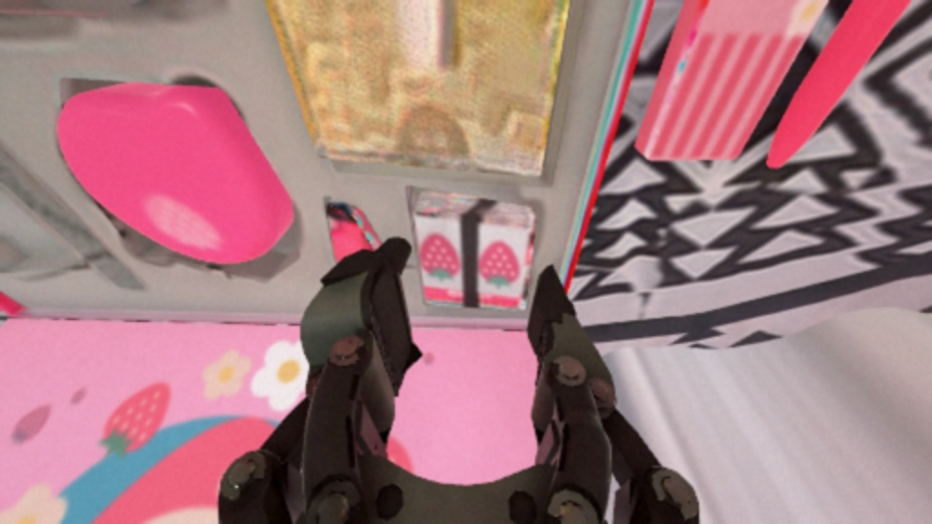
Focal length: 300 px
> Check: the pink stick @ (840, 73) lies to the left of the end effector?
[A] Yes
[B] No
[B] No
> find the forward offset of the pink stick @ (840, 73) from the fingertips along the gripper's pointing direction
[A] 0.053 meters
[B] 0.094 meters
[A] 0.053 meters
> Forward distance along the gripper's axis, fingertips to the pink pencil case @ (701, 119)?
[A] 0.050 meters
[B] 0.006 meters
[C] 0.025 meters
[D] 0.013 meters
[A] 0.050 meters
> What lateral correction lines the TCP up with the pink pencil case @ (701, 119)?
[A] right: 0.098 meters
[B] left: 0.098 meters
[A] right: 0.098 meters
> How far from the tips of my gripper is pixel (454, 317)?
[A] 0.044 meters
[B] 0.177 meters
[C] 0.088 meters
[A] 0.044 meters
